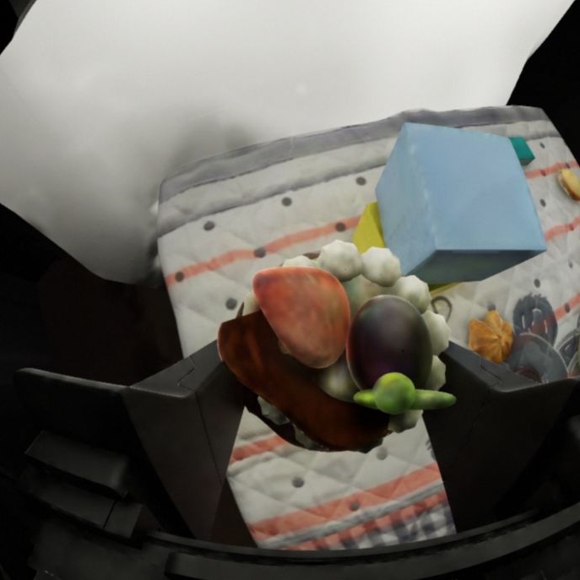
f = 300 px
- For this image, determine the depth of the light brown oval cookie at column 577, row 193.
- approx. 221 mm
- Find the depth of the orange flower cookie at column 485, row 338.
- approx. 196 mm
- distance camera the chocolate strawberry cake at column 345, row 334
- approx. 70 mm
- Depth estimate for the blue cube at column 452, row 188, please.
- approx. 104 mm
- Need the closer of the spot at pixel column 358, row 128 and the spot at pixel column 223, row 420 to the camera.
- the spot at pixel column 223, row 420
